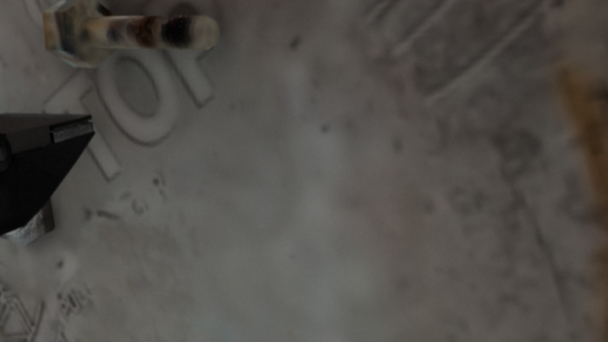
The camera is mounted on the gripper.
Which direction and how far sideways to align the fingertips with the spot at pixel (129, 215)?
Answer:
Right: 18 millimetres.
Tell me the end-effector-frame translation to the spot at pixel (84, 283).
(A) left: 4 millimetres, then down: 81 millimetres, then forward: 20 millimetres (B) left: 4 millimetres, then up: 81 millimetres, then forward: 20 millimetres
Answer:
(A)
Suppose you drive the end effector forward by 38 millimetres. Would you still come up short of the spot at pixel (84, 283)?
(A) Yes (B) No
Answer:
(B)
